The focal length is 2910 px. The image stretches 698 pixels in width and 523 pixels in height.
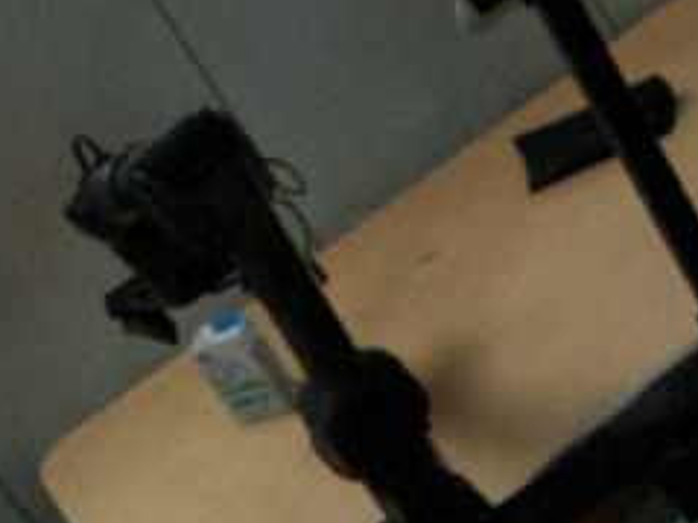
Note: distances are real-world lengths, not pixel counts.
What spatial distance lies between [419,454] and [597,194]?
0.55m

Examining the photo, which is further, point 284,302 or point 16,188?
point 16,188

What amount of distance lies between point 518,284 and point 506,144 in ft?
0.92

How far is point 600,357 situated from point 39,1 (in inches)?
27.69

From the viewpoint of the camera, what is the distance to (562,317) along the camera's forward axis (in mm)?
2829

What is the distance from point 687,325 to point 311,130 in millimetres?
591

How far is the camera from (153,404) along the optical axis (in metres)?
3.10

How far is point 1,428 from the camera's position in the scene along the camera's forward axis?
10.233 feet

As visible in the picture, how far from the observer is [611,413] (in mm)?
2667

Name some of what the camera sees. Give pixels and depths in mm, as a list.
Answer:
- black curved container (588, 147): 3014 mm

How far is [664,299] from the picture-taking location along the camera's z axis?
276.3 cm

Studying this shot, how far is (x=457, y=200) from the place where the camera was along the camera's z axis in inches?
122.59

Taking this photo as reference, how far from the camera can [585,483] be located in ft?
8.25

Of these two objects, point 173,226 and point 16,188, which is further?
point 16,188

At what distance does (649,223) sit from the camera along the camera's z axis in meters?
2.88

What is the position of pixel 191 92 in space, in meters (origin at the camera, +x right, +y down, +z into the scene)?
(-0.167, -0.179, 3.077)

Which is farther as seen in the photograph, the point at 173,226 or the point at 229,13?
the point at 229,13

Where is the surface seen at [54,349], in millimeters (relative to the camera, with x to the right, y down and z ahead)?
(-314, 93, 3112)
